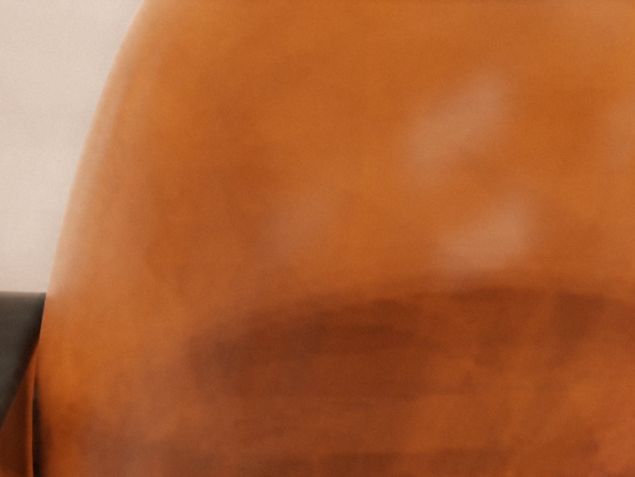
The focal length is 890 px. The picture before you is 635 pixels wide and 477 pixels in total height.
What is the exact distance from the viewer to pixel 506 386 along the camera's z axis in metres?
0.030

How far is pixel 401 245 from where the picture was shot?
2.8cm

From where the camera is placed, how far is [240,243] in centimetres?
3.0

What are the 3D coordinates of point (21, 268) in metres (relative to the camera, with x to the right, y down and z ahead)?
(-0.032, 0.003, 0.095)

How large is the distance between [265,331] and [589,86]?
0.043 ft

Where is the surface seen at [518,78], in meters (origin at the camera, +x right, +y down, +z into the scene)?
(0.006, -0.005, 0.026)

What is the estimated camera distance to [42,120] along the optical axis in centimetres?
8.8

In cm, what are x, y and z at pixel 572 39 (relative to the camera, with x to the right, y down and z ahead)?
(0.7, -0.6, 2.6)

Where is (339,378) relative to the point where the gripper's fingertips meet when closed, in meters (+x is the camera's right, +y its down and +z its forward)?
(0.000, -0.005, -0.029)

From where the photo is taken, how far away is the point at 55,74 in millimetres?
87

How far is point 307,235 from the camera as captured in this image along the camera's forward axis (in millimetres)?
29

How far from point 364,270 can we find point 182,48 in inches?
0.41

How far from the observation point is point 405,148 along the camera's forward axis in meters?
0.027

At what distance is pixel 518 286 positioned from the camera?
2.8 cm

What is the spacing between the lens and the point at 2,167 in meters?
0.090

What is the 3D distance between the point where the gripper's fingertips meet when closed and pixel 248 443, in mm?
27
